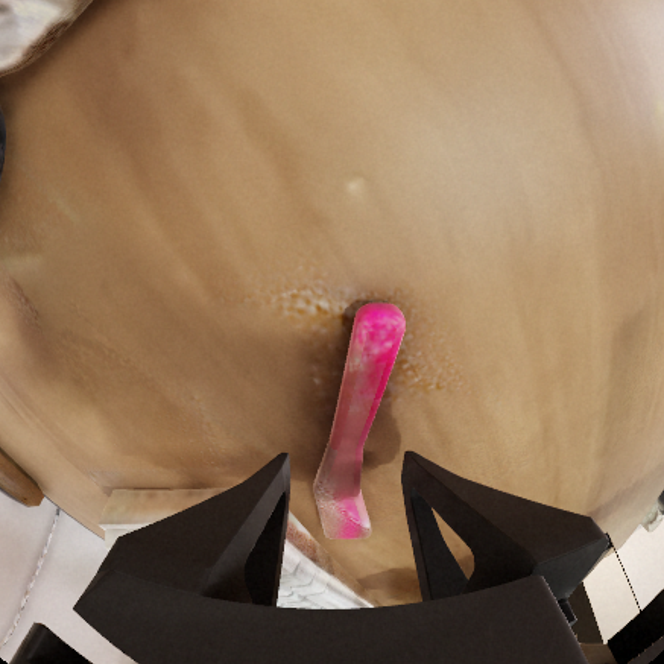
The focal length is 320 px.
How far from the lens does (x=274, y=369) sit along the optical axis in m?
0.099

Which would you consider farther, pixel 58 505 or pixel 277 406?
pixel 58 505

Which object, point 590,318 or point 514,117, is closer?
point 514,117

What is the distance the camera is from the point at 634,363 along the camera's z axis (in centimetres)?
10.4

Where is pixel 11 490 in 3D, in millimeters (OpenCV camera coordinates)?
(-235, 120, 133)

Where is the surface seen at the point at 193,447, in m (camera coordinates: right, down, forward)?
(-0.057, 0.048, 0.119)

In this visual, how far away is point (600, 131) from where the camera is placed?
5.9cm

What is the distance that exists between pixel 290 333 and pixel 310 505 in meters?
0.096

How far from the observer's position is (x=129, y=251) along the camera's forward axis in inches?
3.09

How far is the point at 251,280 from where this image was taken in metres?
0.084

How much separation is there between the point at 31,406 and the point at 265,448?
0.429ft

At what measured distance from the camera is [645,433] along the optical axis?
13.6 cm

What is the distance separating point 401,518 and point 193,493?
107mm

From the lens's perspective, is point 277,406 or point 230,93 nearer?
point 230,93

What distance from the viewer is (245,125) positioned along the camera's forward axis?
0.064 m

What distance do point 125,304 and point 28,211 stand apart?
0.051 m

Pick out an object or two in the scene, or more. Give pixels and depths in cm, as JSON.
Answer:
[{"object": "pink bar", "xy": [360, 409], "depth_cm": 9.6}]

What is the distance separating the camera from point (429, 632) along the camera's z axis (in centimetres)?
2.8
